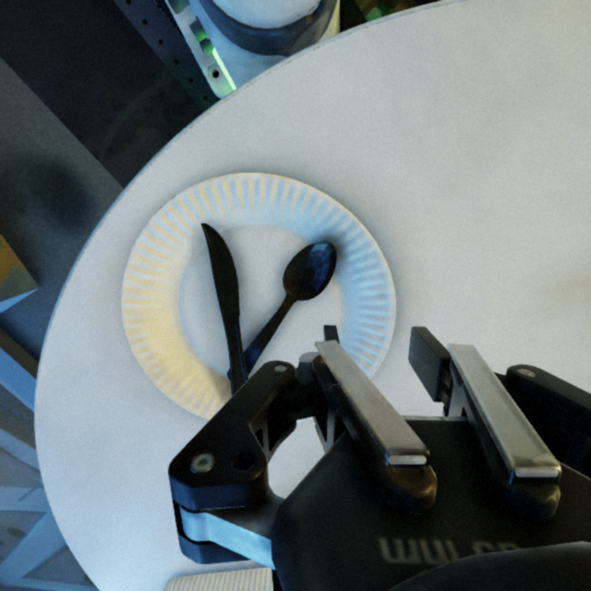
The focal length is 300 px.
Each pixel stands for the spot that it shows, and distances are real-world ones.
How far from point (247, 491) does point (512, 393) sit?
0.323 ft

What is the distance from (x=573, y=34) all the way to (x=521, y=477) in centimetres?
29.6

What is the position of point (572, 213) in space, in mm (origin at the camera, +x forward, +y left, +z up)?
(243, -224, 66)

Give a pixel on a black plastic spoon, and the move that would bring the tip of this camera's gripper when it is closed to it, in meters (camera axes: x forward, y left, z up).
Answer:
(319, 255), offset (0.073, 0.024, 0.057)

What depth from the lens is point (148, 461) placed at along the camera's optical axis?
31.8 cm

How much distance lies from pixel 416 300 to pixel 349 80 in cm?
17.8

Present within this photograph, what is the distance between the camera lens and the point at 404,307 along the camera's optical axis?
0.267 m

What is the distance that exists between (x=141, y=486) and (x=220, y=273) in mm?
265

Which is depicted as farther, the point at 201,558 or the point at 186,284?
the point at 186,284

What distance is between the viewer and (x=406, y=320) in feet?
0.887

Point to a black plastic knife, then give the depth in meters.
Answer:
[226, 286], 0.245 meters

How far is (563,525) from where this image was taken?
0.198 feet

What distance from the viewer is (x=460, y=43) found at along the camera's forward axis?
206 mm

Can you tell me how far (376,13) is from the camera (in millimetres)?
355

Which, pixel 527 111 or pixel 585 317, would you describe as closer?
pixel 527 111

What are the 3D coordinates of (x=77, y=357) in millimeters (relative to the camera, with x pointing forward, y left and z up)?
(279, 203, -58)

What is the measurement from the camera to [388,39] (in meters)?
0.205

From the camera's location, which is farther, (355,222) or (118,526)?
(118,526)

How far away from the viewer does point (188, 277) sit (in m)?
0.252
